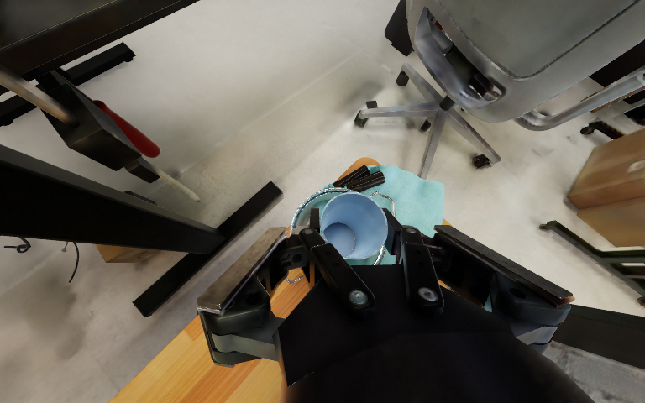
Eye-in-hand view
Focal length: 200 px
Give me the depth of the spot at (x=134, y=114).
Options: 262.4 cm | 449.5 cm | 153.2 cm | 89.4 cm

89.4 cm

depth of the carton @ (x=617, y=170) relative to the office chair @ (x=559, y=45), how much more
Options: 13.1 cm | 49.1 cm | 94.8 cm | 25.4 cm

49.1 cm

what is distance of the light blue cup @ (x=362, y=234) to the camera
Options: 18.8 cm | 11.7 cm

18.8 cm

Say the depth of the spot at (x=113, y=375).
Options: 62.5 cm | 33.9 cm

62.5 cm

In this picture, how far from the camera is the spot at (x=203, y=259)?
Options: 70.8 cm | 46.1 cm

70.8 cm

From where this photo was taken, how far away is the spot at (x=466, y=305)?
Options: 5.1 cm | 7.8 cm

7.8 cm

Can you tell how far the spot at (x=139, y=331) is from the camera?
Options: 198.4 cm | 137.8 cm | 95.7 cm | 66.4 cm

66.4 cm

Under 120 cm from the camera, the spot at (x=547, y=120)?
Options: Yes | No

Yes

